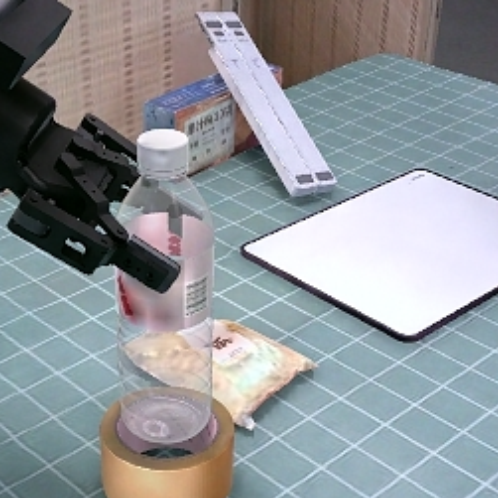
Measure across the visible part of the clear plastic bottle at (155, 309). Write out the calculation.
Real span ≈ 6.2 cm
Opposite edges: (117, 309), (212, 309)
Apparent span = 212 − 117 = 95 px
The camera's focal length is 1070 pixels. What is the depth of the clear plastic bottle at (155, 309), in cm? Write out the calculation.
Depth = focal length × real span ÷ apparent span = 1070 × 6.2 ÷ 95 = 69.8 cm
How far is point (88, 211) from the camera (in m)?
0.66
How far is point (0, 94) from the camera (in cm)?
64.8
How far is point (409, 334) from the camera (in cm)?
96.3
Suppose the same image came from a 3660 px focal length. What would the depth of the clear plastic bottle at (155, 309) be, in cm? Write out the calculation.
Depth = focal length × real span ÷ apparent span = 3660 × 6.2 ÷ 95 = 238.9 cm
